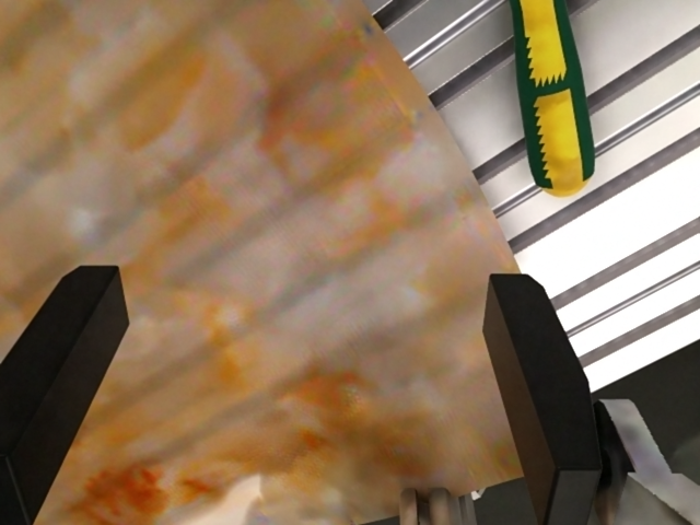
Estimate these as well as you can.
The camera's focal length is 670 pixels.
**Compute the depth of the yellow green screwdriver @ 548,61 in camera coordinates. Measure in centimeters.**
I'd say 25.0 cm.

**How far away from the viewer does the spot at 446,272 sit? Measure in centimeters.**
Close to 30.3 cm.

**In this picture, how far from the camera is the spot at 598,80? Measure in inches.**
Roughly 10.9 in from the viewpoint.

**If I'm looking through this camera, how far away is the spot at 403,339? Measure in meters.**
Estimated at 0.319 m.

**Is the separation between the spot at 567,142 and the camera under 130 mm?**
Nope

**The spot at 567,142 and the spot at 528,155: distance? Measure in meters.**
My estimate is 0.019 m.

